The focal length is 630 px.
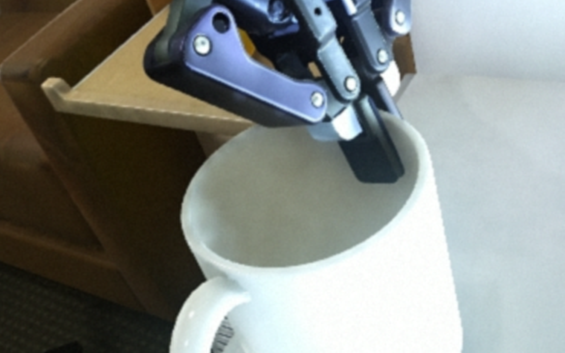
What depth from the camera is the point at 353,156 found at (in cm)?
25.3

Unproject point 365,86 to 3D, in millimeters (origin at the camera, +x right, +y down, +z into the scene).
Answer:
(32, -34, 242)

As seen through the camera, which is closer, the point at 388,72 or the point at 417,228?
the point at 417,228

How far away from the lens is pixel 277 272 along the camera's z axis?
7.62 inches

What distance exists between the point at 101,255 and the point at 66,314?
1.217 feet

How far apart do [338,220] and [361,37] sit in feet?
0.32

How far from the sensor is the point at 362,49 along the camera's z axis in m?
0.23

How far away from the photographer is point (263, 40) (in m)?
0.23

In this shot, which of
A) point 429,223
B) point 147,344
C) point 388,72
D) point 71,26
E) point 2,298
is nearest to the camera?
point 429,223

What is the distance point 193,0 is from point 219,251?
0.336ft

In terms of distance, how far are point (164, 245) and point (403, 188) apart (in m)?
0.90

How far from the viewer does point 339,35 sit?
0.25m

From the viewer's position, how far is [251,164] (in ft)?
0.87

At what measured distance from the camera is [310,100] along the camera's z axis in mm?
213

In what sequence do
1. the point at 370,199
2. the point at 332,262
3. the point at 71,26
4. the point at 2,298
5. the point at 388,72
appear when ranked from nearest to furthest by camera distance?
the point at 332,262
the point at 388,72
the point at 370,199
the point at 71,26
the point at 2,298

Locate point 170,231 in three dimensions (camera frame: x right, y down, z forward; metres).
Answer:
(-0.199, 0.097, 1.119)

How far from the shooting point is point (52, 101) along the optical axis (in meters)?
0.76

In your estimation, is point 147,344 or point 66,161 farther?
point 147,344

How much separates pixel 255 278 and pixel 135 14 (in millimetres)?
854

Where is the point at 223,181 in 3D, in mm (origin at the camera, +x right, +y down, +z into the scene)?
(-24, 2, 257)

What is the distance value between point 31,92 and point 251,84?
75.2 centimetres

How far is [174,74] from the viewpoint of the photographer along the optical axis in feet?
0.63

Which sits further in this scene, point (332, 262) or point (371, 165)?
point (371, 165)
